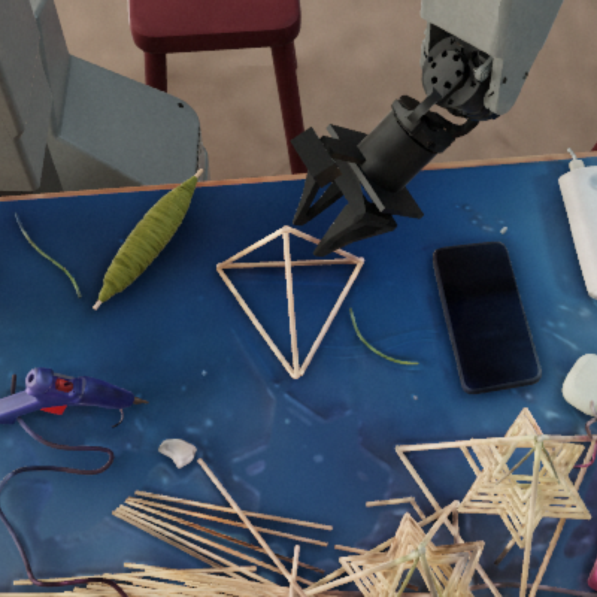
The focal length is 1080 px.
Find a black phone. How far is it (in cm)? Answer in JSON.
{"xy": [490, 333], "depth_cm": 110.5}
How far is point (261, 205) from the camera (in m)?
1.175
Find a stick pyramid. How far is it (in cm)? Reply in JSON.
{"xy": [360, 261], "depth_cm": 113.5}
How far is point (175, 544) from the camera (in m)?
0.999
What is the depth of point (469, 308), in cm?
111.7
